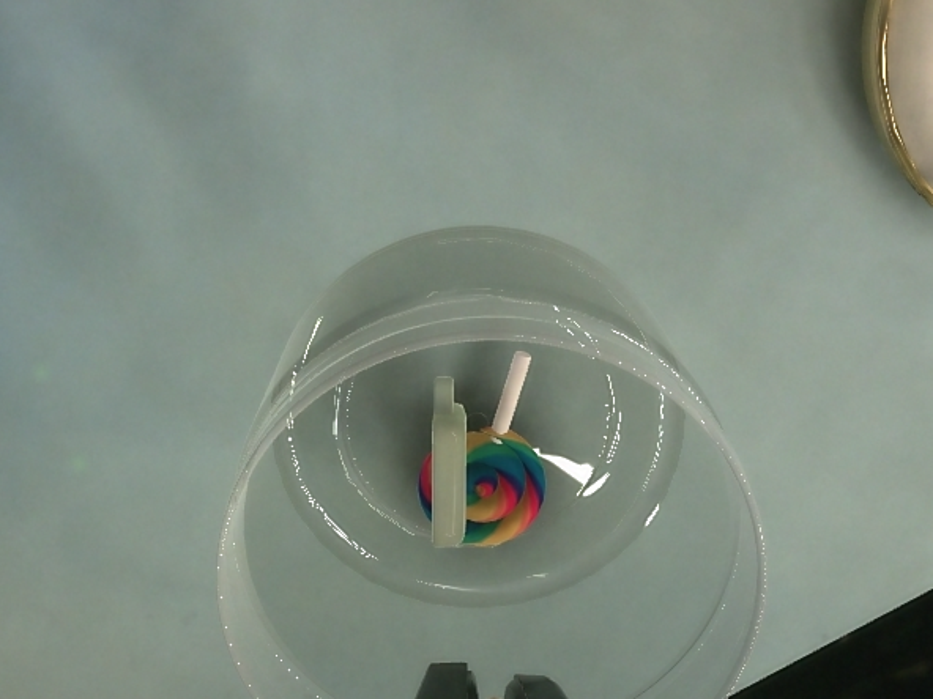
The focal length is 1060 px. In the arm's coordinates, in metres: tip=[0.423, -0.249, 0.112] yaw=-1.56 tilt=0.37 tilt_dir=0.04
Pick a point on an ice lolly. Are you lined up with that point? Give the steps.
Ice lolly: pixel (456, 517)
Spot straight below the gripper: (469, 363)
Offset right in the image ≈ -0.003 m
Offset up in the image ≈ -0.023 m
Image right, in the arm's axes = (cos(yaw), sin(yaw)) = (cos(-1.56), sin(-1.56)) = (0.011, -1.000)
Image up, in the arm's axes = (-sin(yaw), cos(yaw)) = (1.000, 0.011)
Move = offset right * image right + offset up * image up = -0.003 * (0.011, -1.000) + (-0.023) * (1.000, 0.011) = (-0.023, 0.003) m
Goal = tip + move = (0.423, -0.249) + (-0.023, 0.003) = (0.400, -0.246) m
Length of the move = sqrt((-0.023)^2 + 0.003^2) = 0.023 m
Lined up (within 0.02 m)? 0.023 >= 0.02, so no
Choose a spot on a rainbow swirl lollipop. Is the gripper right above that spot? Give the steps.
Rainbow swirl lollipop: pixel (494, 502)
Spot straight below the gripper: (469, 363)
Offset right in the image ≈ 0.005 m
Offset up in the image ≈ -0.028 m
Image right, in the arm's axes = (cos(yaw), sin(yaw)) = (cos(-1.56), sin(-1.56)) = (0.011, -1.000)
Image up, in the arm's axes = (-sin(yaw), cos(yaw)) = (1.000, 0.011)
Move = offset right * image right + offset up * image up = 0.005 * (0.011, -1.000) + (-0.028) * (1.000, 0.011) = (-0.028, -0.005) m
Goal = tip + move = (0.423, -0.249) + (-0.028, -0.005) = (0.395, -0.254) m
Length of the move = sqrt((-0.028)^2 + (-0.005)^2) = 0.028 m
Lined up (within 0.02 m)? 0.028 >= 0.02, so no
